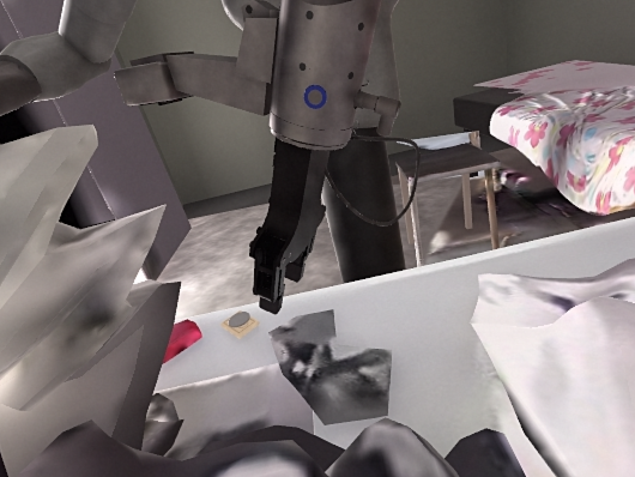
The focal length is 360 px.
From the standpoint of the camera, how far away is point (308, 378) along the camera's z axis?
28.2 cm

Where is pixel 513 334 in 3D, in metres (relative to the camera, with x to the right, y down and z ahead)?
(0.119, 0.058, 0.213)

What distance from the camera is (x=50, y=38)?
2.027ft

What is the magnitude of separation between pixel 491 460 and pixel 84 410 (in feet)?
0.614

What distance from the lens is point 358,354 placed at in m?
0.303

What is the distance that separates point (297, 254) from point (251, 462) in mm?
184

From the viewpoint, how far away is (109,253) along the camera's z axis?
5.88 inches

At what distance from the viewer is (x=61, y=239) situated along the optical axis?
0.471ft

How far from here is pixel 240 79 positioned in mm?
233

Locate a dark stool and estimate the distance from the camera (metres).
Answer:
[451,155], 1.619 metres

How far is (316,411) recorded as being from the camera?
0.836 feet

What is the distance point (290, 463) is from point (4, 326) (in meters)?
0.104

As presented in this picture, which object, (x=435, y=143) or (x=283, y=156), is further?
(x=435, y=143)

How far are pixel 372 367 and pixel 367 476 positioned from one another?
158mm

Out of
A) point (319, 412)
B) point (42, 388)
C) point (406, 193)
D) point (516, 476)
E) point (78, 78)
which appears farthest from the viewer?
point (406, 193)

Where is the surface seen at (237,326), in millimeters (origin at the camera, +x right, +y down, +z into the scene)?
(-79, 89, 374)

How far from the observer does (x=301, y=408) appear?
0.891 ft

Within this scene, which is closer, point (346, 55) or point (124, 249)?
point (124, 249)
